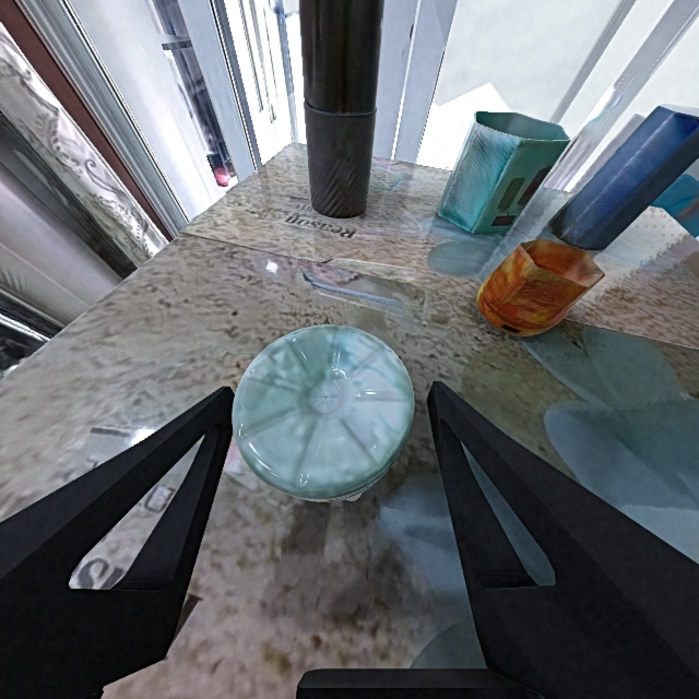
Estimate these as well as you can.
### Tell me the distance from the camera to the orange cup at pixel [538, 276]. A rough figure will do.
Roughly 6in.

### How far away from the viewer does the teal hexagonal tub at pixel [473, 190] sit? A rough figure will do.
Roughly 10in.

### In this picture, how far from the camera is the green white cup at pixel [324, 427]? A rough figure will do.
Roughly 3in.

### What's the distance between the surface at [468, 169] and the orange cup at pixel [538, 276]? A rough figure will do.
Roughly 7in.

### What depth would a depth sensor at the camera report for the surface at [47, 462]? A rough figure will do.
Roughly 5in.

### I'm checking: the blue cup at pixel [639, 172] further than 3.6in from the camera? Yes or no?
Yes.

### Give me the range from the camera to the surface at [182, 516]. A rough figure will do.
Roughly 3in.

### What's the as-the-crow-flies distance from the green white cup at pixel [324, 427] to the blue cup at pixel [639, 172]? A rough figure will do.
Roughly 16in.

